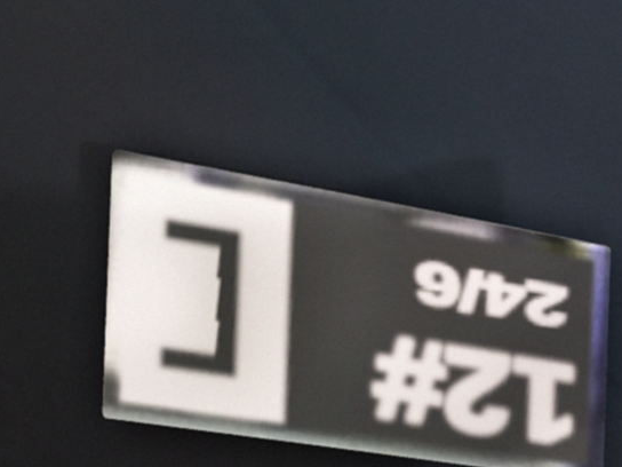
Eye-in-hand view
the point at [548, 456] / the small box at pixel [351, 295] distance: 3 centimetres
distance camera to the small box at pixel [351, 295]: 9 centimetres
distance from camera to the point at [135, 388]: 9 centimetres
